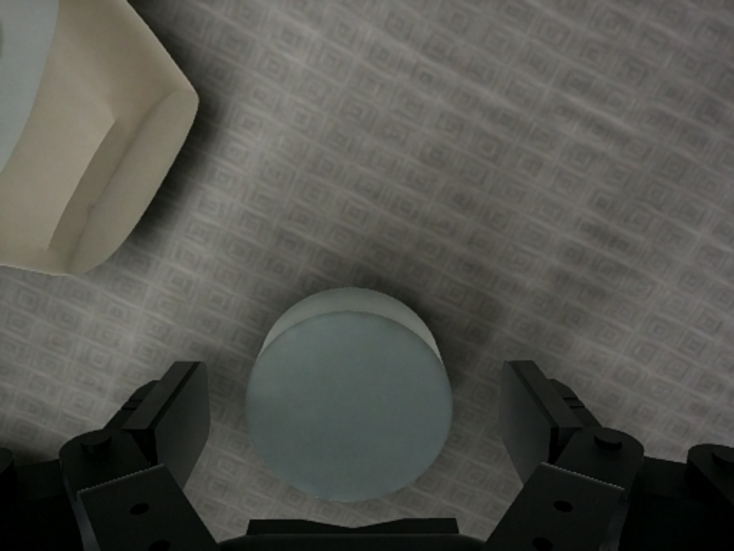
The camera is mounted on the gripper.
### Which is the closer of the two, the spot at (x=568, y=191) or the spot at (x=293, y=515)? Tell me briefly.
The spot at (x=568, y=191), I think.

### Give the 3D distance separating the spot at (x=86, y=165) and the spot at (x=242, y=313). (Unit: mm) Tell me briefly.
About 64 millimeters, straight-line.

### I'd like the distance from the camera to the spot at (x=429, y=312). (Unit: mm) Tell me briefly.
Roughly 157 millimeters from the viewpoint.

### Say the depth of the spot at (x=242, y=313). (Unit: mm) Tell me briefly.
It's about 156 millimeters away.

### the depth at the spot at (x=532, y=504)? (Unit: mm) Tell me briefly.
The depth is 78 millimeters.

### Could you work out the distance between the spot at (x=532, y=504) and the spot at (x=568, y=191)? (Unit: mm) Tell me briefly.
I'd say 94 millimeters.

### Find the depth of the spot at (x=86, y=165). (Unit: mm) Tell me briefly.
Roughly 101 millimeters.

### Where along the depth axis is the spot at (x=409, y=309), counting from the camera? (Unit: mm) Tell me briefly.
Looks like 154 millimeters.

